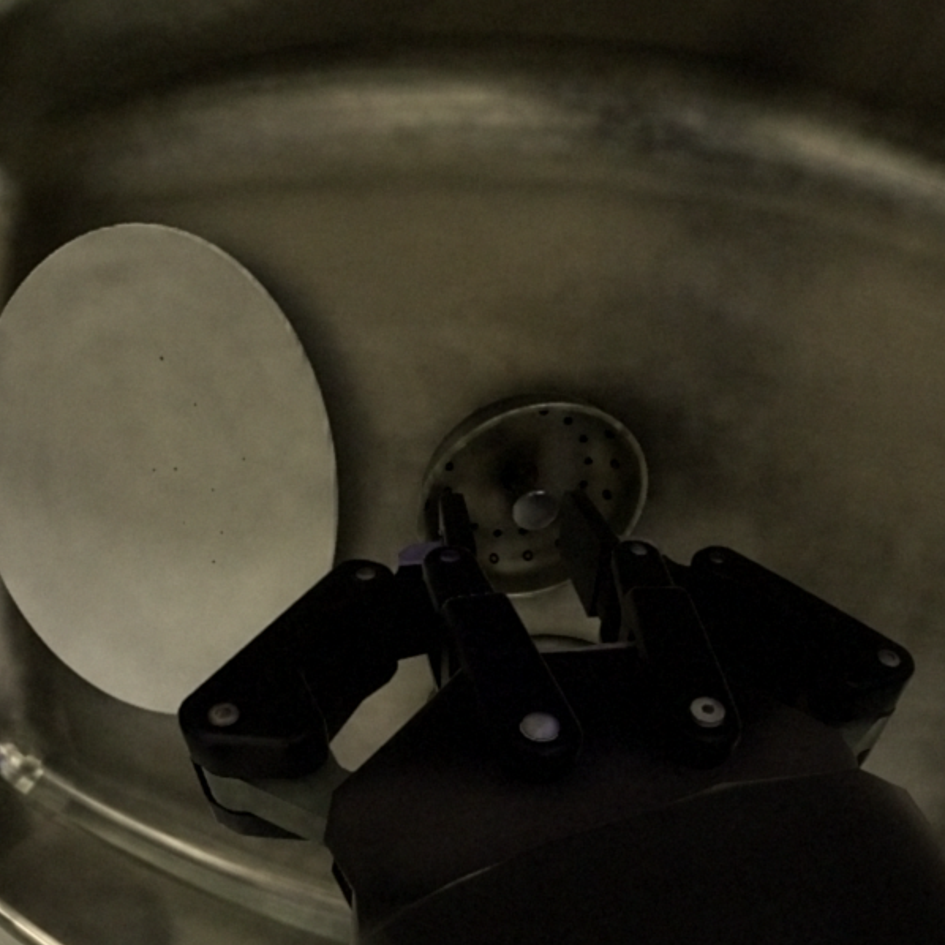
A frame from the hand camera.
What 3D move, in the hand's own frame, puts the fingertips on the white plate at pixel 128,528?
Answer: 6.9 inches to the left, 1.8 inches down, 3.1 inches forward.
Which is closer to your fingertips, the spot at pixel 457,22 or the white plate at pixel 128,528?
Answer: The spot at pixel 457,22.
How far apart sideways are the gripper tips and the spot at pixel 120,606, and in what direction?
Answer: 7.3 inches to the left.
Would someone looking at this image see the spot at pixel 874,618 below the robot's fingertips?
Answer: Yes.
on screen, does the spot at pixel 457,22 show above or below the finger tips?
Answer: Above.
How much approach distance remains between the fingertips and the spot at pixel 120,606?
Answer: Approx. 2.7 inches.
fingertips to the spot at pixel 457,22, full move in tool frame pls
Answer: 0.7 inches to the left, 6.3 inches up, 1.5 inches forward.
